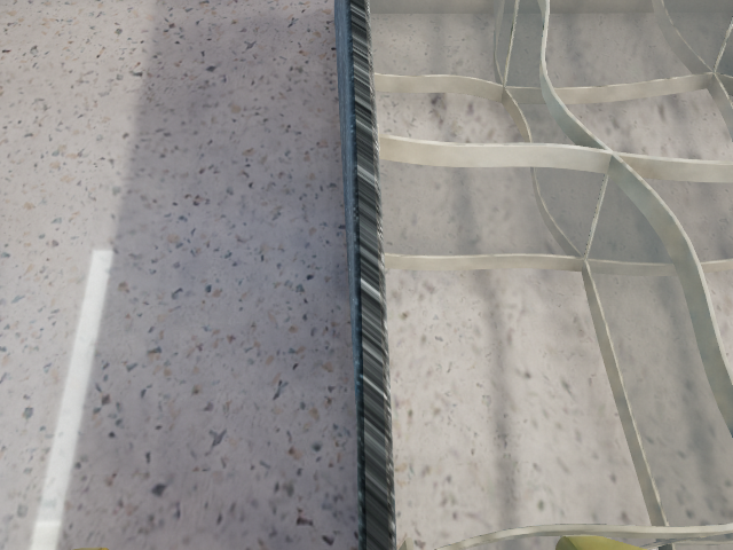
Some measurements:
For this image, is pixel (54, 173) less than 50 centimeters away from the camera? Yep.
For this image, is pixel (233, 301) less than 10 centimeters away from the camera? Nope.
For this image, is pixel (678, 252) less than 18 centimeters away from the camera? Yep.
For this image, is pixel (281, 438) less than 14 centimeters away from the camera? Nope.
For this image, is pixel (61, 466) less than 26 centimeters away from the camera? Yep.
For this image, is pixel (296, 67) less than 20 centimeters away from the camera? Nope.
